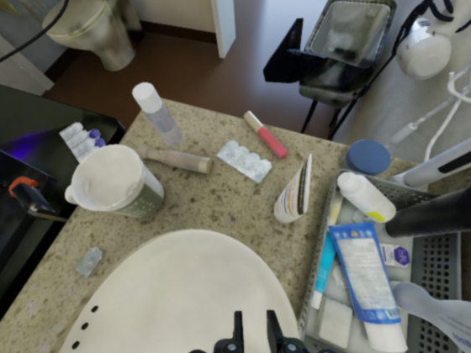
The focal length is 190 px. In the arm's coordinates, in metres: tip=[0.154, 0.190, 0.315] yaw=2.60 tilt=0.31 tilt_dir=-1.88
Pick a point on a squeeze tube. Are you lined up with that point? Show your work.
Squeeze tube: at (364, 255)
Going straight down, the gripper lands at: (252, 284)
Gap right in the picture ≈ 0.150 m
Gap up in the picture ≈ 0.053 m
Picture right, in the arm's axes = (cos(yaw), sin(yaw)) = (cos(2.60), sin(2.60)) = (-0.857, 0.516)
Picture up, in the arm's axes = (-sin(yaw), cos(yaw)) = (-0.516, -0.857)
Move = gap right × picture right + gap up × picture up = 0.150 × (-0.857, 0.516) + 0.053 × (-0.516, -0.857) = (-0.156, 0.032) m
New position = tip + move = (0.154, 0.190) + (-0.156, 0.032) = (-0.002, 0.222) m
Length of the move = √((-0.156)² + 0.032²) = 0.159 m
Lined up (within 0.02 m)? 0.159 ≥ 0.02, so no
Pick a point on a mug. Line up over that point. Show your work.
Mug: at (112, 165)
Going straight down, the gripper lands at: (252, 284)
Gap right in the picture ≈ -0.206 m
Gap up in the picture ≈ 0.181 m
Picture right, in the arm's axes = (cos(yaw), sin(yaw)) = (cos(2.60), sin(2.60)) = (-0.857, 0.516)
Picture up, in the arm's axes = (-sin(yaw), cos(yaw)) = (-0.516, -0.857)
Move = gap right × picture right + gap up × picture up = -0.206 × (-0.857, 0.516) + 0.181 × (-0.516, -0.857) = (0.083, -0.261) m
New position = tip + move = (0.154, 0.190) + (0.083, -0.261) = (0.237, -0.071) m
Length of the move = √(0.083² + (-0.261)²) = 0.274 m
Lined up to begin with (within 0.02 m)? 0.274 ≥ 0.02, so no
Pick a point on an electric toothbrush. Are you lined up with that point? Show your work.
Electric toothbrush: at (440, 167)
Going straight down, the gripper lands at: (252, 284)
Gap right in the picture ≈ 0.240 m
Gap up in the picture ≈ 0.155 m
Picture right, in the arm's axes = (cos(yaw), sin(yaw)) = (cos(2.60), sin(2.60)) = (-0.857, 0.516)
Picture up, in the arm's axes = (-sin(yaw), cos(yaw)) = (-0.516, -0.857)
Move = gap right × picture right + gap up × picture up = 0.240 × (-0.857, 0.516) + 0.155 × (-0.516, -0.857) = (-0.286, -0.009) m
New position = tip + move = (0.154, 0.190) + (-0.286, -0.009) = (-0.132, 0.181) m
Length of the move = √((-0.286)² + (-0.009)²) = 0.286 m
Lined up (within 0.02 m)? 0.286 ≥ 0.02, so no
